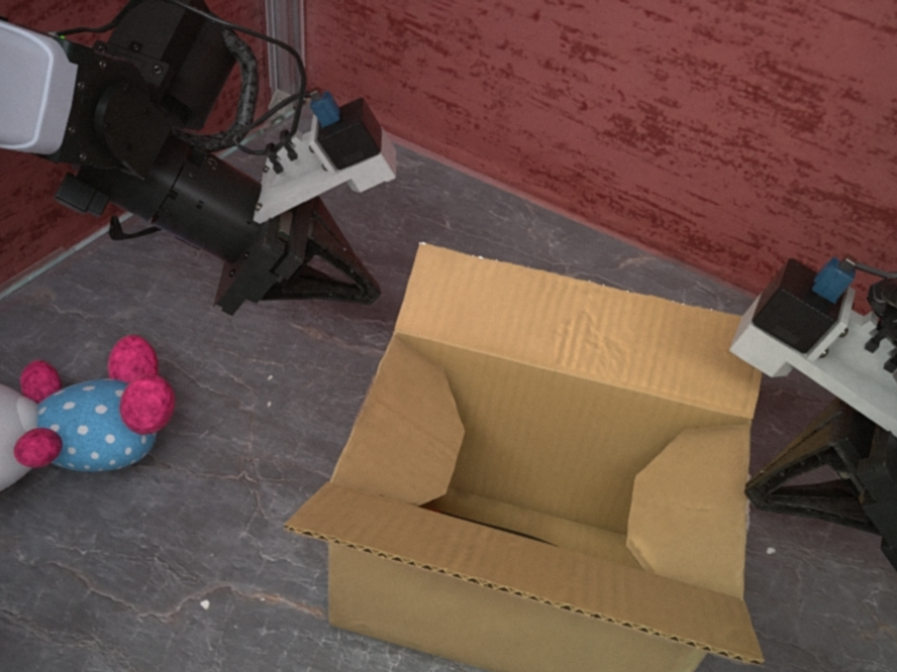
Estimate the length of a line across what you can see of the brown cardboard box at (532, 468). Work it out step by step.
Physical size: about 23.5 cm
Edges: (354, 417), (748, 531)
Size in pixels = sqrt((748 - 354)^2 + (531 - 417)^2) = 410 px
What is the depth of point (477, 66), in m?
0.924
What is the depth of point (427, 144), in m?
1.031
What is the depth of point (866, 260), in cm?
82.9
